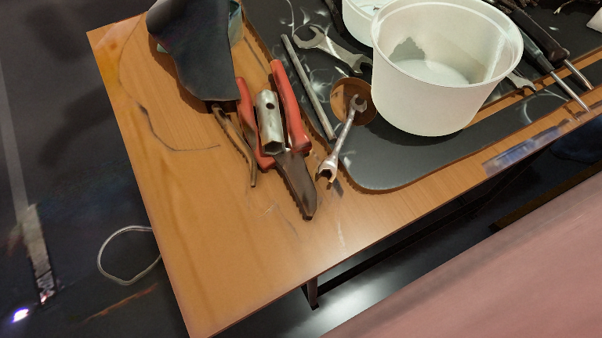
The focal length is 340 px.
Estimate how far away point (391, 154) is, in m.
0.412
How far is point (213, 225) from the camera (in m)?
0.388
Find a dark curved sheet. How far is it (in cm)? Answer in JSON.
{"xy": [205, 46], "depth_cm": 43.8}
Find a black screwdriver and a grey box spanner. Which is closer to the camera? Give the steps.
Black screwdriver: at (546, 44), depth ≈ 46.1 cm
Grey box spanner: at (273, 135), depth ≈ 38.8 cm
Depths: 38.8 < 46.1
Answer: grey box spanner
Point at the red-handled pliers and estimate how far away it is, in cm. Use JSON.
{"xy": [287, 159], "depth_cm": 40.1}
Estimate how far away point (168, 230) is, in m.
0.386
